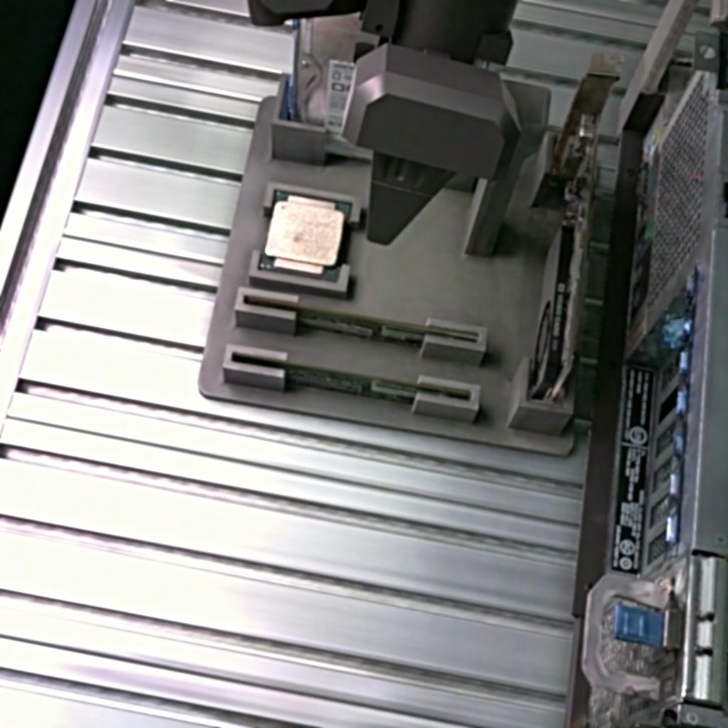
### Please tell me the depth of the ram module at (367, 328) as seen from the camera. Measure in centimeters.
About 69.3 centimetres.

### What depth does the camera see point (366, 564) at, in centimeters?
About 66.5 centimetres.

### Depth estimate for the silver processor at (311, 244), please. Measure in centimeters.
About 71.3 centimetres.

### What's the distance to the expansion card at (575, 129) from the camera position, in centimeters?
About 69.8 centimetres.

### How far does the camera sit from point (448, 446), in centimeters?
About 69.4 centimetres.

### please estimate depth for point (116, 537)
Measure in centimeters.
About 66.1 centimetres.

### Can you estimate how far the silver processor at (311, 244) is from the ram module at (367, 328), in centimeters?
About 6.3 centimetres.

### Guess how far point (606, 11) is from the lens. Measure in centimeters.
About 82.2 centimetres.

